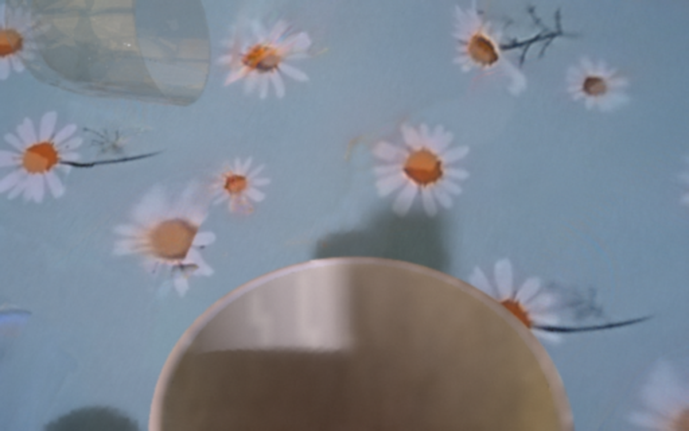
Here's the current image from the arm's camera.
closest to cam between the spot at 206,369 and the spot at 608,318? Reply in plain English.
=> Comparing the spot at 206,369 with the spot at 608,318, the nearer to the camera is the spot at 206,369.
how far between the spot at 206,369 and the spot at 542,290
Use cm. No need to be exact. Reply in plain English.
=> The estimated distance from the spot at 542,290 to the spot at 206,369 is 20cm.
What's the distance from my viewpoint to the spot at 190,315 in cm? No need to be exact. Reply in plain English.
=> Looking through the camera, the spot at 190,315 is about 23cm away.
the spot at 552,354 or the spot at 335,89 nearer to camera
Reply in plain English.
=> Comparing how far the spot at 552,354 and the spot at 335,89 are from the camera, the nearer is the spot at 552,354.
